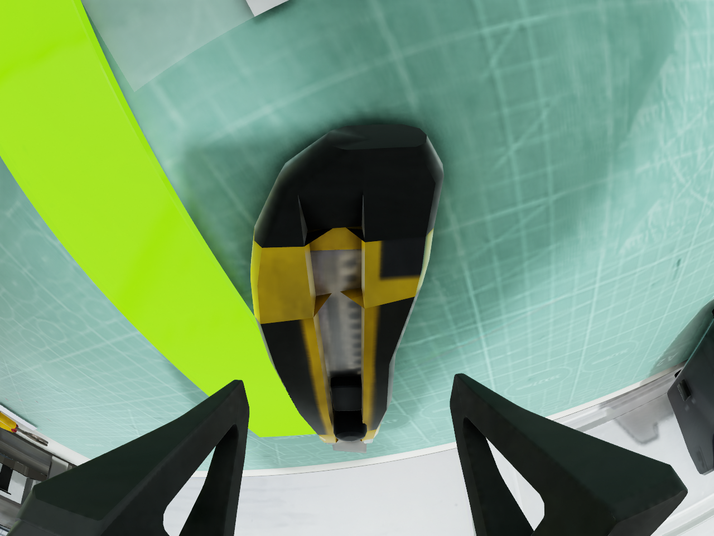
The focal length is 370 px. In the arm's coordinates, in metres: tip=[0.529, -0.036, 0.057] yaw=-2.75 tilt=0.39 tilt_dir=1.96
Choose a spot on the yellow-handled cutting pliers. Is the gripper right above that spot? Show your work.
Yellow-handled cutting pliers: at (6, 422)
Spot straight below the gripper: (348, 368)
Gap right in the image ≈ -0.377 m
Gap up in the image ≈ -0.187 m
Image right, in the arm's axes = (cos(yaw), sin(yaw)) = (cos(-2.75), sin(-2.75)) = (-0.924, -0.382)
Image up, in the arm's axes = (-sin(yaw), cos(yaw)) = (0.382, -0.924)
Move = gap right × image right + gap up × image up = -0.377 × (-0.924, -0.382) + (-0.187) × (0.382, -0.924) = (0.277, 0.317) m
Target = tip + move = (0.529, -0.036) + (0.277, 0.317) = (0.806, 0.281) m
Distance to move = √(0.277² + 0.317²) = 0.421 m
Lined up (within 0.02 m)? 0.421 ≥ 0.02, so no
